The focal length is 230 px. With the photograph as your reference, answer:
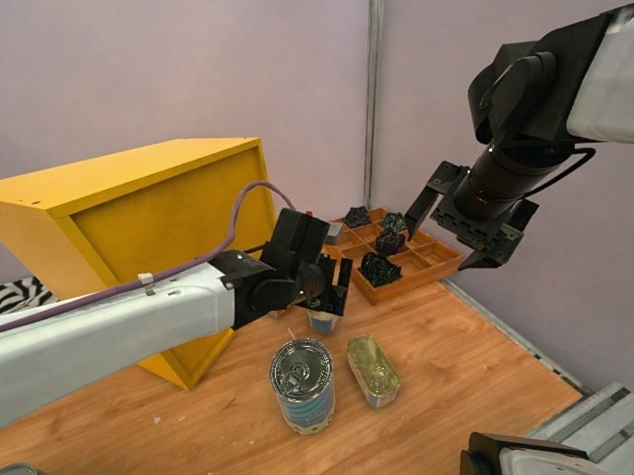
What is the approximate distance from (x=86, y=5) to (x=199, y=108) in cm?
24.1

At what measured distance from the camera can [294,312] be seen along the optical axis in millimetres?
530

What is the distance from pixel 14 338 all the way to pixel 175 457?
1.067ft

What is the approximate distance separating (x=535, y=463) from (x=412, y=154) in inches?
25.54

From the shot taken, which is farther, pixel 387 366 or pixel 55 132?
pixel 55 132

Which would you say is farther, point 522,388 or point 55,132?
point 55,132

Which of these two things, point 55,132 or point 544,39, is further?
point 55,132

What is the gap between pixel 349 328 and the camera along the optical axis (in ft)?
1.576

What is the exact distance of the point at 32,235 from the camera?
0.888 feet

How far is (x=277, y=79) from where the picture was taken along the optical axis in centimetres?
65.0

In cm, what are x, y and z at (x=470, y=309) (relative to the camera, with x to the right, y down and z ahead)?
(33.3, 15.8, 49.7)

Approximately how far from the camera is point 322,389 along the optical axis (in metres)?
0.286

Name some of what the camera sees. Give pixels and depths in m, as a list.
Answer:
- gold-lidded sardine can (378, 368): 0.358 m
- blue soup can (311, 382): 0.295 m

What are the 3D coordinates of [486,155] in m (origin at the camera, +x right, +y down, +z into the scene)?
(0.161, -0.077, 0.223)

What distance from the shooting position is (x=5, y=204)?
24.8cm

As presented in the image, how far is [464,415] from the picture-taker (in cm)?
33.6

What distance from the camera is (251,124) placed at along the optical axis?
2.221 feet

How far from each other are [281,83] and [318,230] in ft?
1.822
